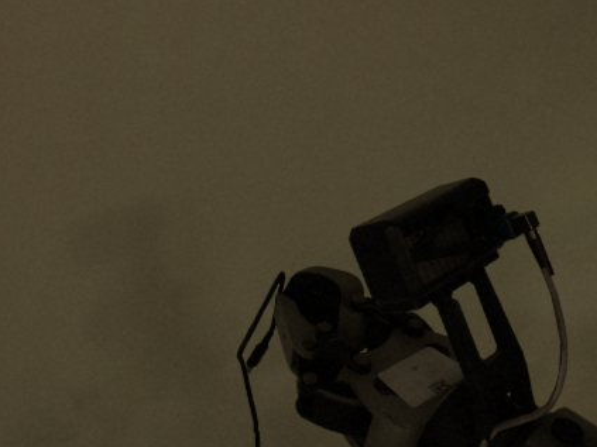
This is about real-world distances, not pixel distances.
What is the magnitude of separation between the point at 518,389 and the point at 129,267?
386 mm

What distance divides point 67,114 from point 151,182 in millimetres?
94

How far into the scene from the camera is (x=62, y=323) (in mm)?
610

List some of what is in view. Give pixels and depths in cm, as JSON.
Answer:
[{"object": "thin black cable", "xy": [264, 347], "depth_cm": 45.3}]

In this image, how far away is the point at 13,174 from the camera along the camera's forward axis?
53.8 centimetres

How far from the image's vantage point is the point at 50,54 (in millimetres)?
516

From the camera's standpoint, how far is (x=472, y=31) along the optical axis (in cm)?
70.3

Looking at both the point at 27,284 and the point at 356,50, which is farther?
the point at 356,50

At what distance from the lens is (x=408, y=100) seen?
69.8 centimetres

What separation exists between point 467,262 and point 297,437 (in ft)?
1.80

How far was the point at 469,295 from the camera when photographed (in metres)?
0.85

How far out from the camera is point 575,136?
2.729ft

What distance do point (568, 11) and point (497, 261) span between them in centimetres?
28.3

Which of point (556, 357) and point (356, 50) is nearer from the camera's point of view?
point (356, 50)

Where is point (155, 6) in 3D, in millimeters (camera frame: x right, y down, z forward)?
(-111, -169, 541)

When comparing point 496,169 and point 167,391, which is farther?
point 496,169

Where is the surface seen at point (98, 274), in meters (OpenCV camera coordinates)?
(-0.171, 0.043, 0.608)

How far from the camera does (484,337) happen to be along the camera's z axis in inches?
35.06
